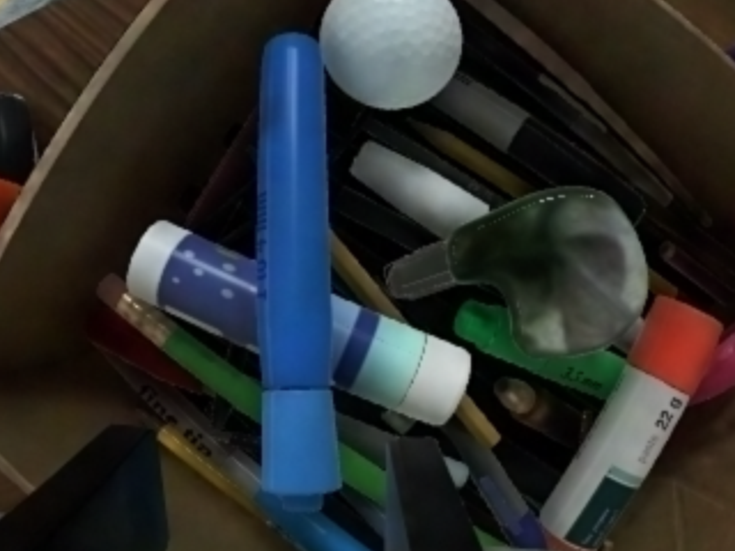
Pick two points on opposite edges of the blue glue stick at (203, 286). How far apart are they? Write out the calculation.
Physical size ≈ 2.2 cm
Endpoints: (188, 320), (222, 245)
Apparent size = √((222 − 188)² + (320 − 245)²) = 82 px
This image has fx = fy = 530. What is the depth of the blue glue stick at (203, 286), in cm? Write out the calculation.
Distance = focal length × physical size ÷ apparent size = 530 × 2.2 ÷ 82 = 14.2 cm
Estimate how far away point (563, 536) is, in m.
0.147
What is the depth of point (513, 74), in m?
0.166
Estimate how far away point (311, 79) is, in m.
0.133
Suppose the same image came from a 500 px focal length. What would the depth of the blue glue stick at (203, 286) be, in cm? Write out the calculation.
Distance = focal length × physical size ÷ apparent size = 500 × 2.2 ÷ 82 = 13.4 cm
